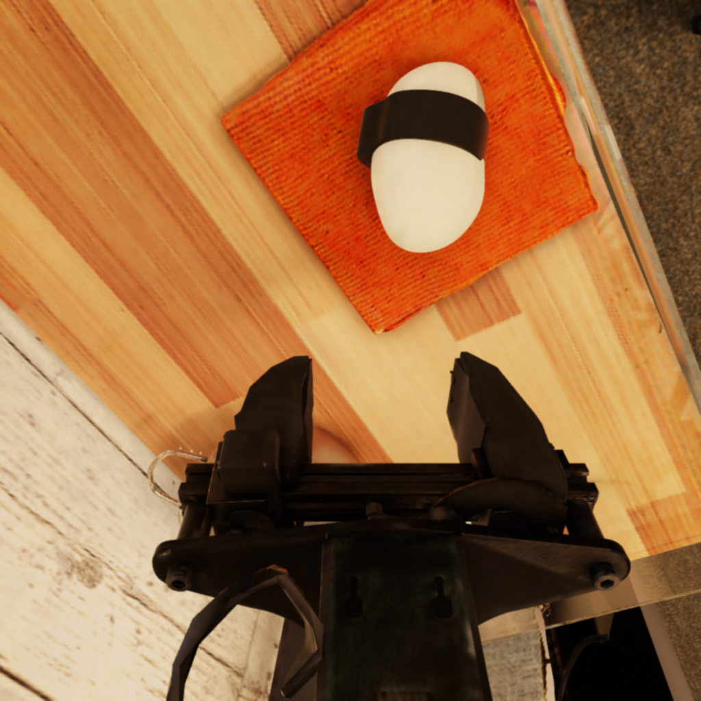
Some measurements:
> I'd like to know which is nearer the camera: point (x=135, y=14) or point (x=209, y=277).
Point (x=135, y=14)
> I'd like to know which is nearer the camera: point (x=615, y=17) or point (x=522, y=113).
Point (x=522, y=113)
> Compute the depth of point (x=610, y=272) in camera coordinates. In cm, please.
About 23.3cm
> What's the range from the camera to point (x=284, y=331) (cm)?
About 26.0cm
